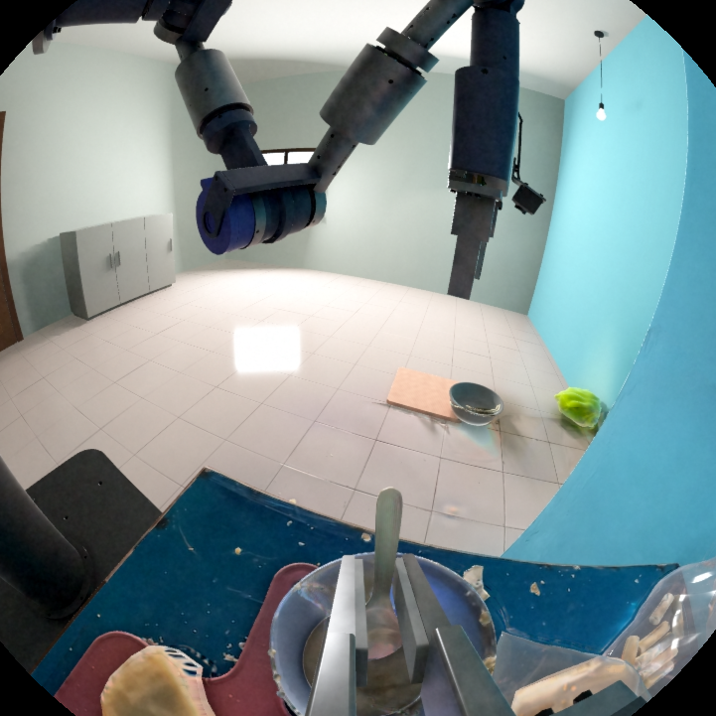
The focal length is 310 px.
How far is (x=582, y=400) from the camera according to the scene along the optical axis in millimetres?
1321

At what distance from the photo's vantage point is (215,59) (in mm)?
235

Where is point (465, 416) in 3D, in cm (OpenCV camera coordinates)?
(52.5, 28.6, 144.7)

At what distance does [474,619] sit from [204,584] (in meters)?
0.16

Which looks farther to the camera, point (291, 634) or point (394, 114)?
point (394, 114)

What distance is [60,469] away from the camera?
0.49m

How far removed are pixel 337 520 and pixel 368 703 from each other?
139mm

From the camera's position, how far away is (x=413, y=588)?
0.07 m

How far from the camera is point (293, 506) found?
0.722 ft

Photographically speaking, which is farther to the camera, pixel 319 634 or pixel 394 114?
pixel 394 114

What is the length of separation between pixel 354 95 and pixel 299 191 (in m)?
0.13

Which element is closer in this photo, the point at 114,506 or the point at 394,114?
the point at 394,114

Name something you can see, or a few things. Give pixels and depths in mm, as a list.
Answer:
- spoon [388, 640]: 106 mm
- green bag [584, 409]: 1242 mm
- tan triangular food [184, 661]: 87 mm
- blue cup [315, 586]: 119 mm
- flat tan board [418, 394]: 1691 mm
- round grey container [487, 407]: 1603 mm

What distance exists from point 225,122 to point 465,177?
0.28 metres

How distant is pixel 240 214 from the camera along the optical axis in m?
0.26

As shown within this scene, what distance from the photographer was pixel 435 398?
5.487 ft

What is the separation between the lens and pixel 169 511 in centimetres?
19.1

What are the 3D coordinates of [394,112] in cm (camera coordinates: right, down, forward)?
(3.7, -24.0, 23.8)
